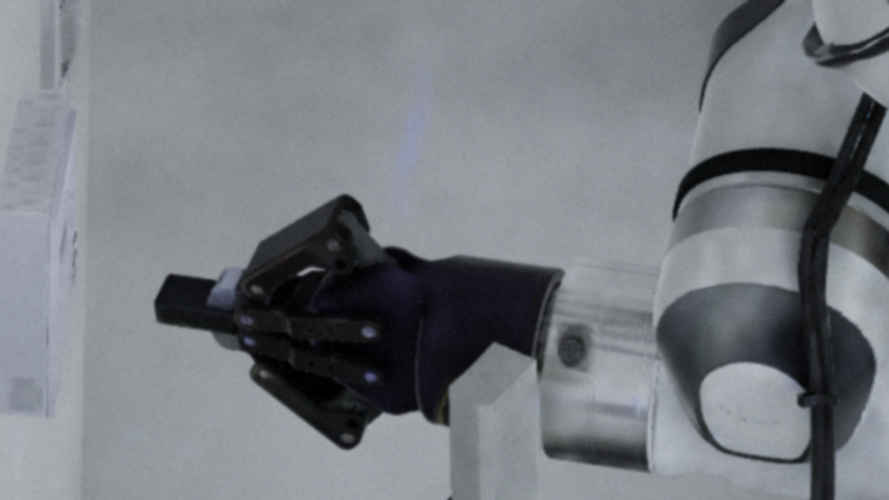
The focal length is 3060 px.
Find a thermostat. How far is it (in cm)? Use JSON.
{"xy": [34, 361], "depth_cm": 129.1}
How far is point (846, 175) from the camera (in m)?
1.162
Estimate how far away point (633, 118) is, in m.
1.664
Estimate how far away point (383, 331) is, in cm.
131.1
